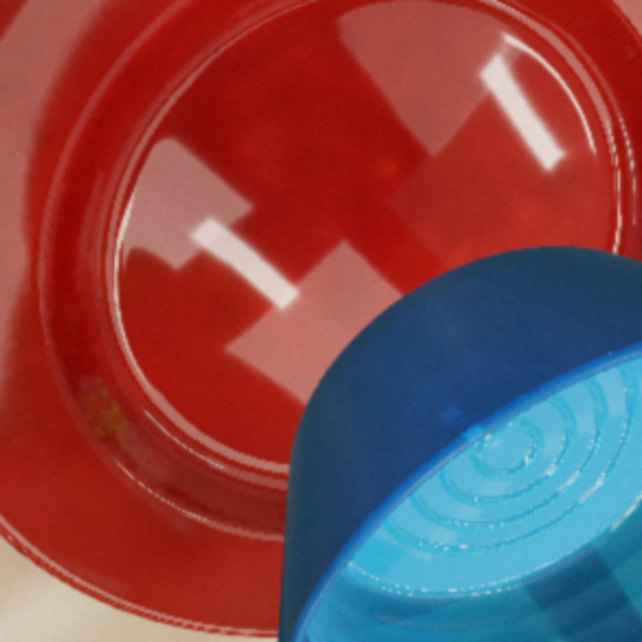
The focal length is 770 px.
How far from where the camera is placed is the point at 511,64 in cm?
21.1

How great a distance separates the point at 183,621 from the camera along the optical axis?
0.822 ft

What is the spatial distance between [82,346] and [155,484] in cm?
5.1

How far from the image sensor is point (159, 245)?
0.21 meters

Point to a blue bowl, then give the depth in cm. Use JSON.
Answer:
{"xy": [632, 484], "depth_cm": 18.2}

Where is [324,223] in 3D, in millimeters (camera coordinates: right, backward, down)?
(1, -218, -29)

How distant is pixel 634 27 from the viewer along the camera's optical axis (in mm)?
202

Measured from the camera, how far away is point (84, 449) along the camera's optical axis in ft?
0.72

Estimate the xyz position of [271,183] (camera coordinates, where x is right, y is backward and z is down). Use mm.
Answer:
(-14, -209, -38)

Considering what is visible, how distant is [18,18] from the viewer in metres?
0.16

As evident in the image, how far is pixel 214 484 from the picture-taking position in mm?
250

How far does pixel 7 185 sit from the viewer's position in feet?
0.58
